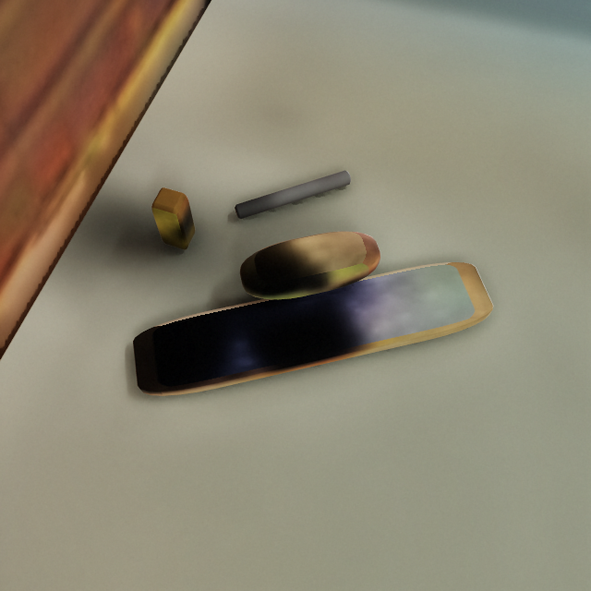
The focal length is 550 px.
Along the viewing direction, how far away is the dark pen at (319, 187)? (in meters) 0.356 m.
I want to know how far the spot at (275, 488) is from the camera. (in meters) 0.285 m.
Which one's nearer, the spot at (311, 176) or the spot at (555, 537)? The spot at (555, 537).
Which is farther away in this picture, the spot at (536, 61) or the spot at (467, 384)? The spot at (536, 61).
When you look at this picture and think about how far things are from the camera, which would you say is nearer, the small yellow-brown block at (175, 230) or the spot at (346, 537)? The spot at (346, 537).
